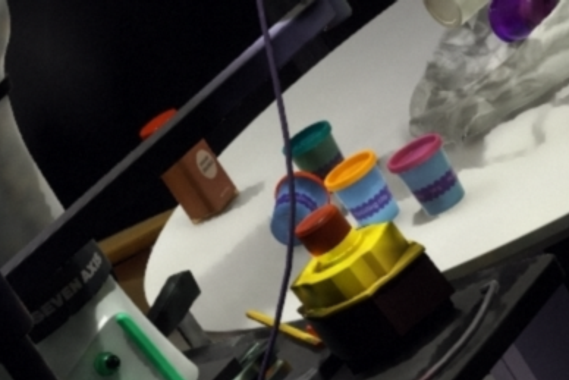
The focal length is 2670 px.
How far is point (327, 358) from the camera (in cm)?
196.0
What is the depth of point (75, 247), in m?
1.655
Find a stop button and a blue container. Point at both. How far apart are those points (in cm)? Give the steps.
Stop button: pixel (384, 288), depth ~ 189.5 cm
Blue container: pixel (367, 197), depth ~ 227.6 cm
Gap across the image ~ 8.7 cm
Depth gap = 227.6 - 189.5 = 38.1 cm
Straight-line distance = sqrt(gap across the image**2 + depth gap**2) = sqrt(8.7**2 + 38.1**2) = 39.1 cm
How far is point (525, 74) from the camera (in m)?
2.328
